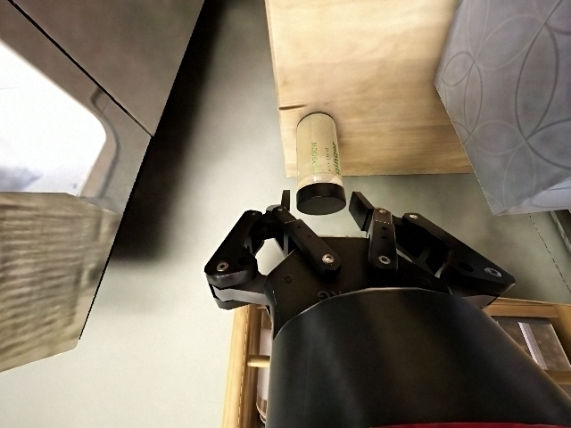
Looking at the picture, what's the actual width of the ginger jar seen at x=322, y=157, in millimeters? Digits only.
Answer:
43
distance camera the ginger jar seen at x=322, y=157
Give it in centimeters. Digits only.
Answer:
15.9
